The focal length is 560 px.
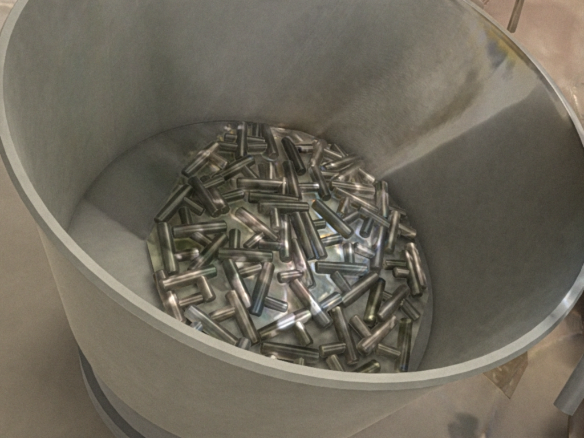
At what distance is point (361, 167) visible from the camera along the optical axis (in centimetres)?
57.8

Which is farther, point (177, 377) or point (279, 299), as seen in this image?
point (279, 299)

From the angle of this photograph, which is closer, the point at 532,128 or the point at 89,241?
the point at 532,128

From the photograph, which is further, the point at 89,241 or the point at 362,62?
the point at 362,62

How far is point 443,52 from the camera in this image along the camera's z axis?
48.0 centimetres

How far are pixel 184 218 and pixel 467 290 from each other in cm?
24.9

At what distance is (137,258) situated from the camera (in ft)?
1.553

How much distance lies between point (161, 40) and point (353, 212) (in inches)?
9.07

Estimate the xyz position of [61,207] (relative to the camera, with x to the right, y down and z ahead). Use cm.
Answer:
(-18.2, -0.9, 44.3)

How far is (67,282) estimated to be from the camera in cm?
29.9

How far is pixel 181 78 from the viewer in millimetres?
524

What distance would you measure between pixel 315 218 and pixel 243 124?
128mm

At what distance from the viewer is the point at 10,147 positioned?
0.859 feet

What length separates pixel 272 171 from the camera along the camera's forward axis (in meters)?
0.541

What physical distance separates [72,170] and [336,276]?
0.237 meters

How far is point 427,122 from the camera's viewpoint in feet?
1.704

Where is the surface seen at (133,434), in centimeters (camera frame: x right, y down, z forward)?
(-14.3, 19.4, 50.4)

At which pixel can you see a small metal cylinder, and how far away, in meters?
[344, 202], 0.535 meters
